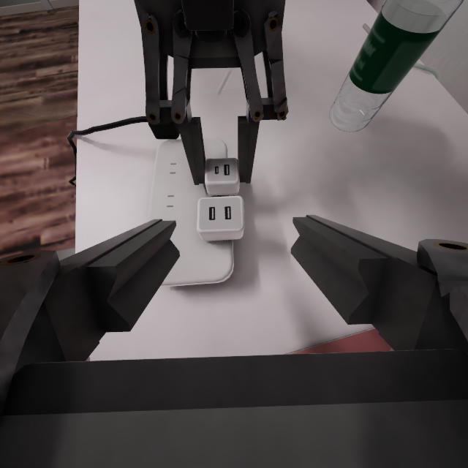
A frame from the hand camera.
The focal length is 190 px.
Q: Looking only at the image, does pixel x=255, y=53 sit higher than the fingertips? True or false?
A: true
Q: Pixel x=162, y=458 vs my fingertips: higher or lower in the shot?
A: lower
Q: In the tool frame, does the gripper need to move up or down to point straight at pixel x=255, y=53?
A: up
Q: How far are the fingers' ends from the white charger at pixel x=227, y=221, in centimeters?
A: 5.3 cm
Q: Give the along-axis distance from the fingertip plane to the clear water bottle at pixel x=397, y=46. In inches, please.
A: 4.8 in
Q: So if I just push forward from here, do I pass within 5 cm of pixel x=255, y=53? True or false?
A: false
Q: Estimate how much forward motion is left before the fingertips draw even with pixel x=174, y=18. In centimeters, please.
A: 3.2 cm
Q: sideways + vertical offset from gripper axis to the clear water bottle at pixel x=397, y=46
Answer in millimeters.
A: 163 mm right / 157 mm up
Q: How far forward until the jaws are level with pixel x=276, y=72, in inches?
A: 1.8 in
